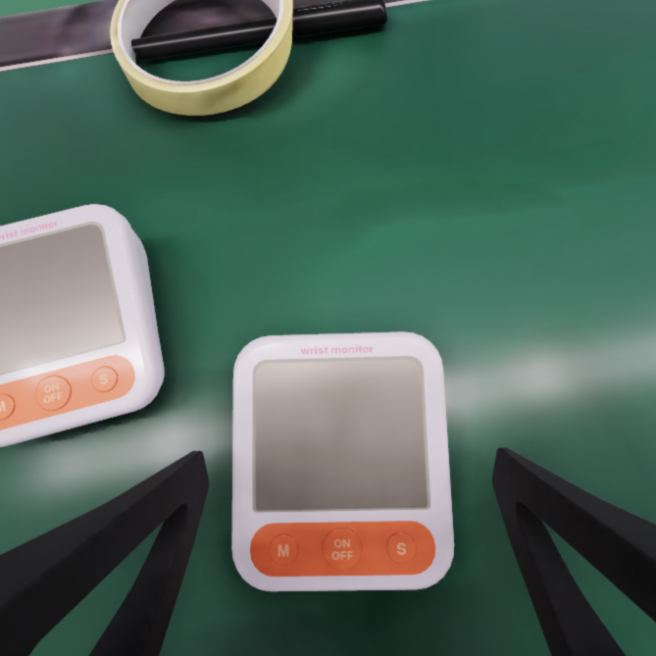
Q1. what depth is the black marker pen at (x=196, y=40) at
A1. 18.7 centimeters

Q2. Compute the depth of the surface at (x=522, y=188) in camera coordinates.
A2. 16.5 centimeters

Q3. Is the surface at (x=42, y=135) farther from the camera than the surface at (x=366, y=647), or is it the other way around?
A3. the surface at (x=42, y=135)

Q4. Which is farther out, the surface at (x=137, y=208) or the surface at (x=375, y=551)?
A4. the surface at (x=137, y=208)

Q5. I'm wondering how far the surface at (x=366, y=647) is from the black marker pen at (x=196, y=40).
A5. 28.0 centimeters

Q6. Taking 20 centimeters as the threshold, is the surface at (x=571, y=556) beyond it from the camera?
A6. no

